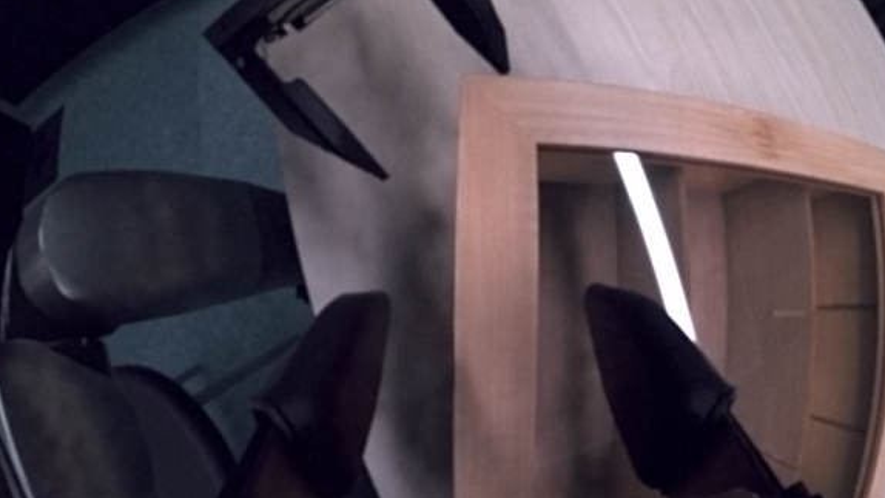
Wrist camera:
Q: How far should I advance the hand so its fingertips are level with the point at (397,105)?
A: Looking down the gripper's axis, the fingertips are behind the point at (397,105) by 5.4 in.
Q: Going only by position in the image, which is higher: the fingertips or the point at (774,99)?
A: The point at (774,99) is higher in the image.
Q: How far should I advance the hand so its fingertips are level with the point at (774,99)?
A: Looking down the gripper's axis, the fingertips are behind the point at (774,99) by 6.0 in.
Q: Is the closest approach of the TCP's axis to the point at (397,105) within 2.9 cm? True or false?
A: False.
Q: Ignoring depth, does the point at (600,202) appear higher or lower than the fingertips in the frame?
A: The point at (600,202) is higher in the frame.
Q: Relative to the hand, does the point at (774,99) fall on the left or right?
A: In this image, the point at (774,99) sits on the gripper's right.
